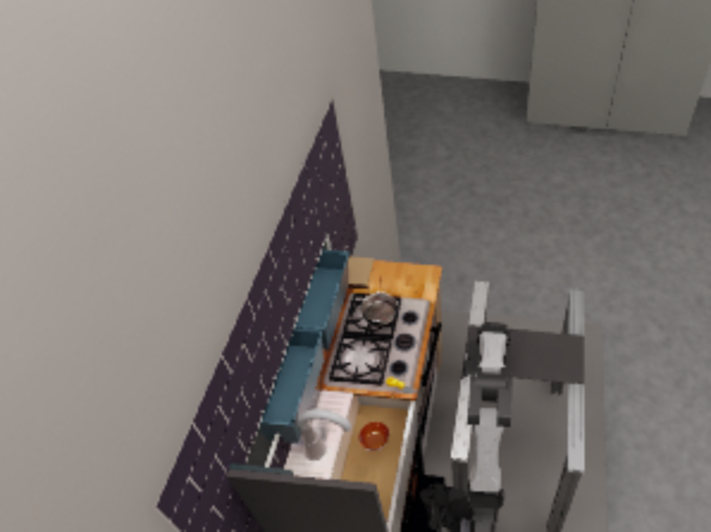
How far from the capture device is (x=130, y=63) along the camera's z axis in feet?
2.870

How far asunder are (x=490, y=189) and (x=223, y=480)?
2267 millimetres

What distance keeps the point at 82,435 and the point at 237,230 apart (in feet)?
1.519

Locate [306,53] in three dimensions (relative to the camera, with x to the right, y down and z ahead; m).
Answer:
(-0.093, -0.476, 1.472)

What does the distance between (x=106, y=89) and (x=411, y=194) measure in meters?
2.454

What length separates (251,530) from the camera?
142.1 cm

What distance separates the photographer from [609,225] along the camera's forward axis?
9.543 feet

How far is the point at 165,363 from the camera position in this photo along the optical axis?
1032 millimetres

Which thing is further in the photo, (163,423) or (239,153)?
(239,153)

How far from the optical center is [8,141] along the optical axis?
708 mm

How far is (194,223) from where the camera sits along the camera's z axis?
1.070 metres

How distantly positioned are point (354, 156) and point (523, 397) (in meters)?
1.011

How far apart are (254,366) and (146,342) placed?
39.0cm

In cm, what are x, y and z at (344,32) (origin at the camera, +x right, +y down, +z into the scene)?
(-1.2, -62.5, 173.3)

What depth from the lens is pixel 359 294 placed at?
1867 mm

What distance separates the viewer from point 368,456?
1.666 m

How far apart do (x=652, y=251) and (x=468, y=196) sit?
94.5 centimetres

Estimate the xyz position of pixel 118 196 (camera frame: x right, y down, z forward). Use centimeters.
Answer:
(-28.2, -8.8, 88.1)

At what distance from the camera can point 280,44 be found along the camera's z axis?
1325 mm
